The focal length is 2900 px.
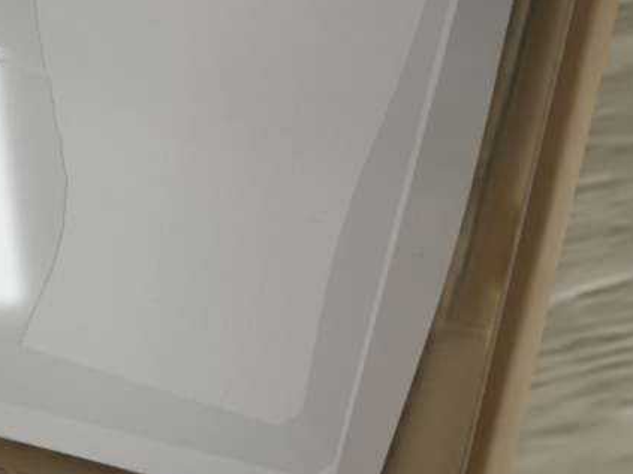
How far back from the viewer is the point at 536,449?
585mm

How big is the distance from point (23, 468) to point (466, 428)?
0.291 ft

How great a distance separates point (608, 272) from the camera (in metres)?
0.588

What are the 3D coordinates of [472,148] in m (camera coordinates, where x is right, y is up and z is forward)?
(0.031, 0.018, 0.582)

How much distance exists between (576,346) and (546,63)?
0.058m

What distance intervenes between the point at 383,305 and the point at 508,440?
0.353 ft

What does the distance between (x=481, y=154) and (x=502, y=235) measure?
1.7cm

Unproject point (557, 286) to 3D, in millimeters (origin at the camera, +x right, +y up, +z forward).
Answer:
(49, -10, 588)

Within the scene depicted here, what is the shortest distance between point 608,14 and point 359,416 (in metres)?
0.126

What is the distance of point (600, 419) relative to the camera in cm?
58.5

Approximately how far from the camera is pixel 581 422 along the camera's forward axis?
58.5 cm

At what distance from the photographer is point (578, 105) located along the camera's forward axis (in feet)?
1.578

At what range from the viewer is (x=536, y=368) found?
1.924 feet

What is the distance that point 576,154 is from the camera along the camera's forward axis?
1.575 ft

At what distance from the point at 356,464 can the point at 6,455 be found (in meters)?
0.070

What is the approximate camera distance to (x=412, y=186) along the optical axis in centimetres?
58.2

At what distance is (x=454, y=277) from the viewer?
0.585 meters

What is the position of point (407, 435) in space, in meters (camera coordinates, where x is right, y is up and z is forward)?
(0.018, -0.040, 0.582)
